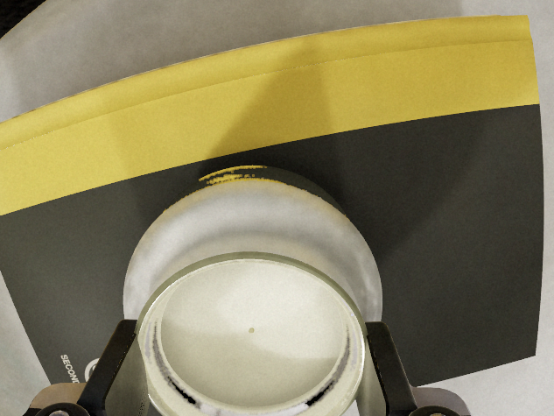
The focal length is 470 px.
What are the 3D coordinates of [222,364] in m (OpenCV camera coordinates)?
(-0.016, 0.046, 0.131)

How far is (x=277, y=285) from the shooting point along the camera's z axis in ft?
0.408

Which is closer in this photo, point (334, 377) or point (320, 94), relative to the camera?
point (334, 377)

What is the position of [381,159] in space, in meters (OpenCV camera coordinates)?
(0.039, -0.019, 0.175)

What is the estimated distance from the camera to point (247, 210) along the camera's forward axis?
0.120 m

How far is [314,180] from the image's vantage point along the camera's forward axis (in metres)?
0.176

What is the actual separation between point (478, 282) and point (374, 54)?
105mm

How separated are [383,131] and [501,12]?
0.474 feet

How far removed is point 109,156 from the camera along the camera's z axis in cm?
17.3

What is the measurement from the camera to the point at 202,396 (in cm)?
13.0

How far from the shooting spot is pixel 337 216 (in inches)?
5.03

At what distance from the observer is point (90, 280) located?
7.32 inches

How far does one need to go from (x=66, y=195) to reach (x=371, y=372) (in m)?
0.138

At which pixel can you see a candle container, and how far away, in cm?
(250, 264), 12.2 cm

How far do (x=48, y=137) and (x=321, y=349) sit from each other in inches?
5.16

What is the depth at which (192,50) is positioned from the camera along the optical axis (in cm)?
24.4
